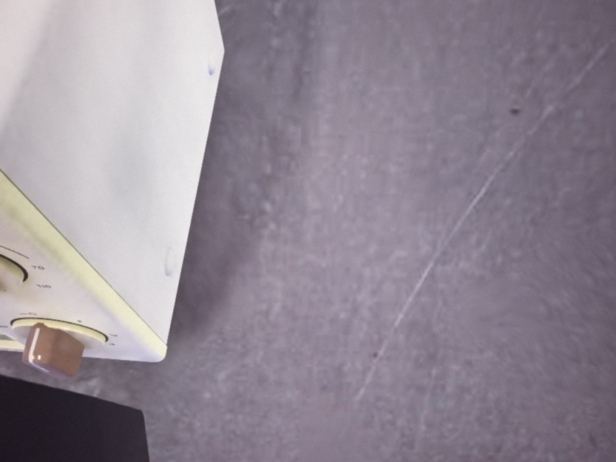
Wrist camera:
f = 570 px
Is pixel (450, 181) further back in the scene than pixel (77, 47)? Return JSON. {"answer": true}
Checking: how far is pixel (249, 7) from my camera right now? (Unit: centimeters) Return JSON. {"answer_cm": 42.2}
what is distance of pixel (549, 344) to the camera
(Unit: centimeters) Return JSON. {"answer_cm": 30.9}
